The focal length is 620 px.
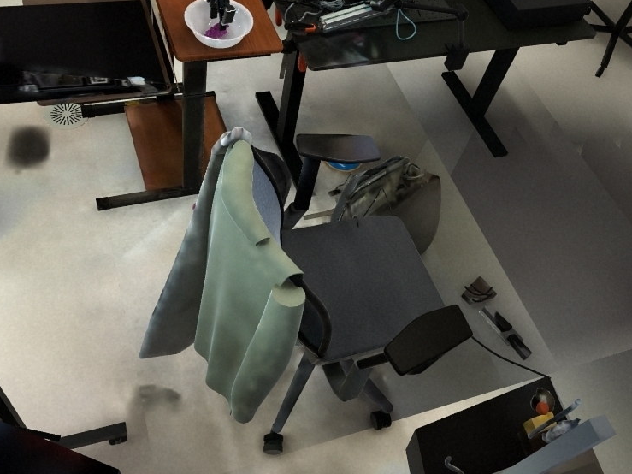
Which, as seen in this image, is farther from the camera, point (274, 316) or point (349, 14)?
point (349, 14)

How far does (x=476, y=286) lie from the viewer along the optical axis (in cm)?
244.6

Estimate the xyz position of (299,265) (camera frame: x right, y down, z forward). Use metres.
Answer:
(-0.046, 0.082, 1.766)

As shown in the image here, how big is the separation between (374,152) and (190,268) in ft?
1.96

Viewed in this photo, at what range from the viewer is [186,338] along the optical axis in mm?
1894

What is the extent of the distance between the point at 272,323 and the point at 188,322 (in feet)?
2.23

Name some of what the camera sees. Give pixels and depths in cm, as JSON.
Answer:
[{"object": "office chair", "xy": [351, 315], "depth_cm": 170.9}]

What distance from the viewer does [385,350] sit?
1399mm

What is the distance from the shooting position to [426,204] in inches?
90.31

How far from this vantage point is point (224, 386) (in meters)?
1.74

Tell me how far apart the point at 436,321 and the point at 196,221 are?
0.63 meters

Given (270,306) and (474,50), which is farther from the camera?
(474,50)

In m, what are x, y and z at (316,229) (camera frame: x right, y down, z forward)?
(0.002, -0.022, 1.851)

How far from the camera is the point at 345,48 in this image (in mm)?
2090

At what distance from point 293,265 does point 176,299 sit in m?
0.62

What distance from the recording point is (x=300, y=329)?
5.564ft

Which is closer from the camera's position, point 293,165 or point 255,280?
point 255,280

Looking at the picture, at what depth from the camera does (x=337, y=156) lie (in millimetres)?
1709
